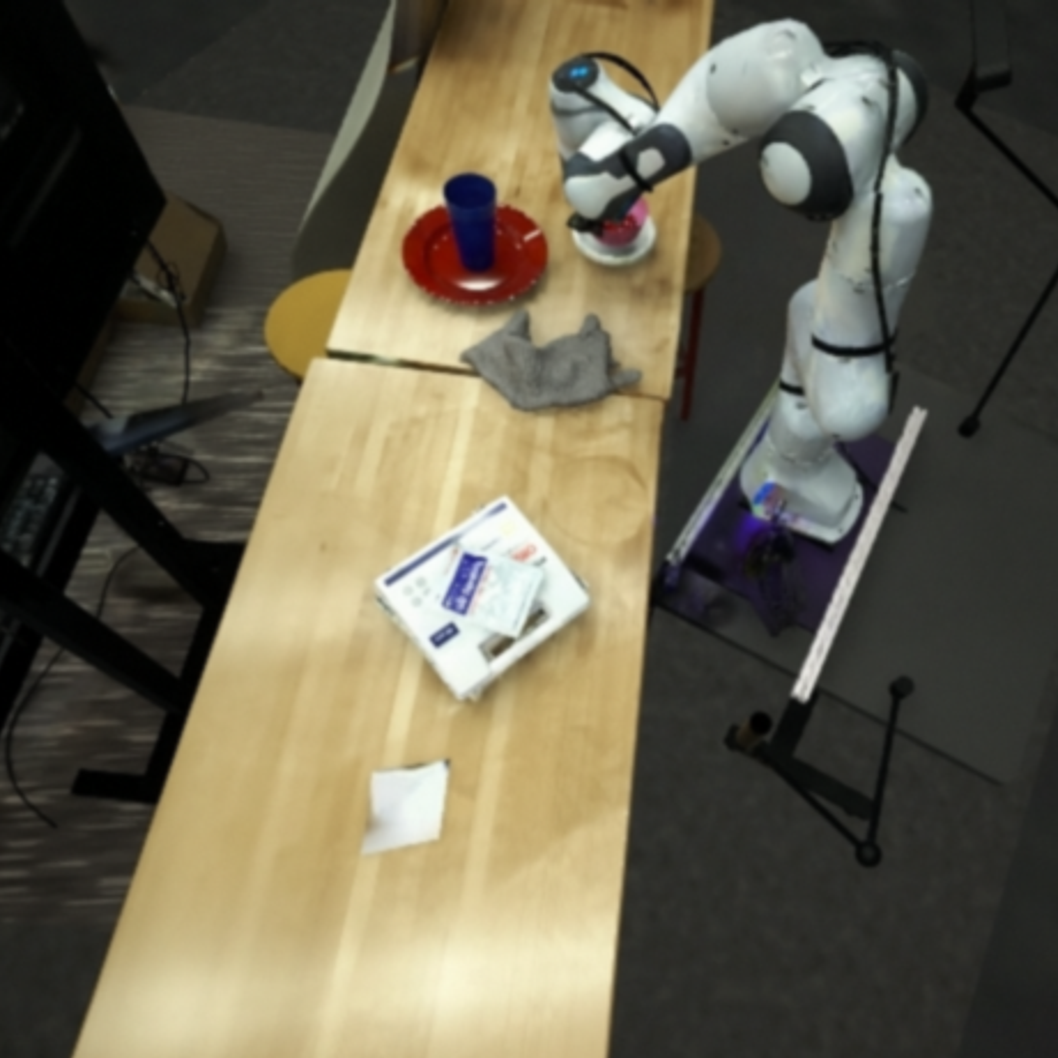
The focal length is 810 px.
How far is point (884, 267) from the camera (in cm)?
93.5
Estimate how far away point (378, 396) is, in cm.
133.3
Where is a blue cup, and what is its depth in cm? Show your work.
Pixel: (477, 251)
Edge pixels: (470, 173), (470, 270)
Span in the image = 270 - 173 = 97 px
True span ~ 16.0 cm
Distance = focal length * true span / span in the image = 810 * 16.0 / 97 = 133.6 cm
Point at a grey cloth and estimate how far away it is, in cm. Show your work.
Pixel: (541, 371)
Edge pixels: (506, 398), (602, 328)
Span in the image = sqrt((602 - 506)**2 + (398 - 328)**2) = 119 px
True span ~ 21.2 cm
Distance = focal length * true span / span in the image = 810 * 21.2 / 119 = 144.3 cm
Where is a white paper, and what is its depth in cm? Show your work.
Pixel: (417, 799)
Edge pixels: (368, 802), (441, 812)
Span in the image = sqrt((441 - 368)**2 + (812 - 802)**2) = 74 px
True span ~ 9.5 cm
Distance = focal length * true span / span in the image = 810 * 9.5 / 74 = 104.0 cm
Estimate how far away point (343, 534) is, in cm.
121.8
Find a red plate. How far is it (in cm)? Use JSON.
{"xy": [426, 267], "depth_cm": 144.8}
